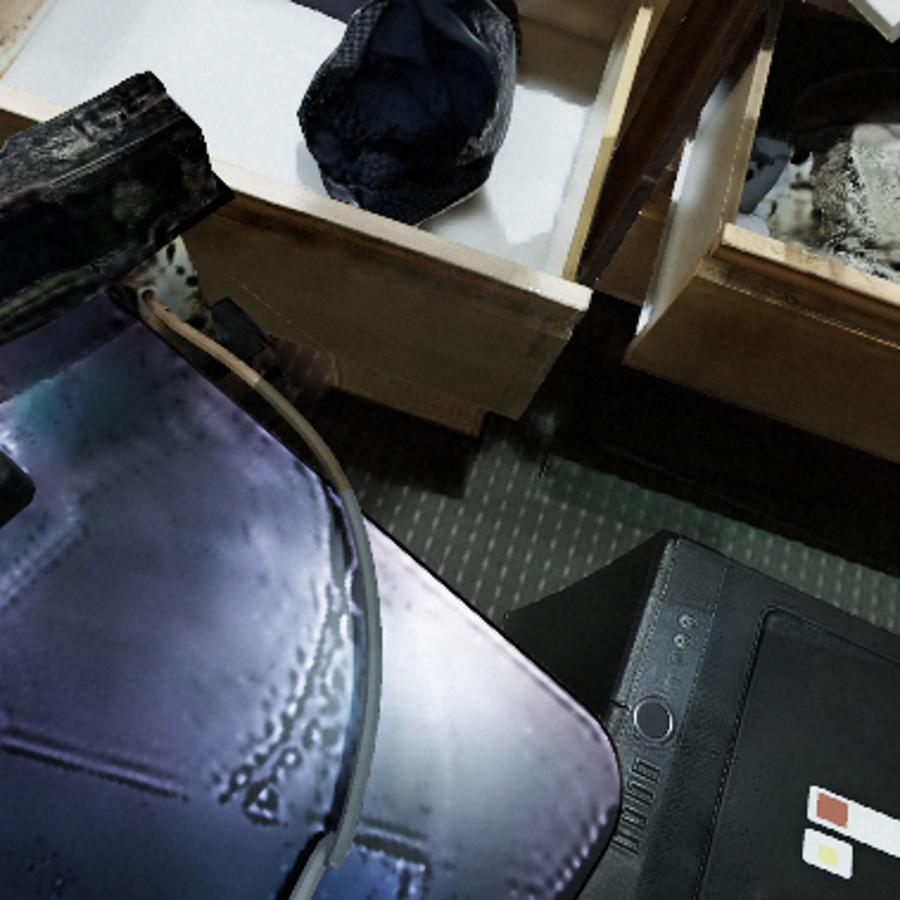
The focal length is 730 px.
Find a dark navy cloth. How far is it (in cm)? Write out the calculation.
Location: (416, 148)
Edges: (339, 45), (499, 149)
Apparent size = √((499 − 339)² + (149 − 45)²) = 191 px
Real size ≈ 18.7 cm
Depth = focal length × real size / apparent size = 730 × 18.7 / 191 = 71.5 cm
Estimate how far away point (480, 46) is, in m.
0.67
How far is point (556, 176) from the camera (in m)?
0.77
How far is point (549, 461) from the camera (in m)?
0.99
